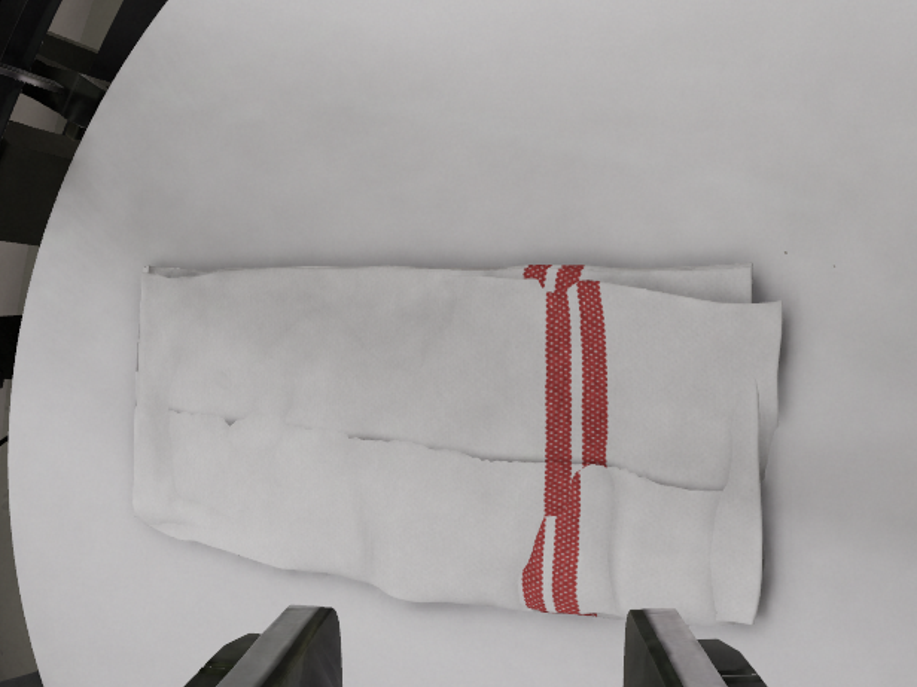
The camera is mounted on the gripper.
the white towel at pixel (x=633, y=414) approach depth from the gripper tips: 18 cm.
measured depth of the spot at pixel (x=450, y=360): 31 cm.
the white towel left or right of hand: Right.
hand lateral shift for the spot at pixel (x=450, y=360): 2 cm left.
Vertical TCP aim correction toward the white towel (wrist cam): Up.
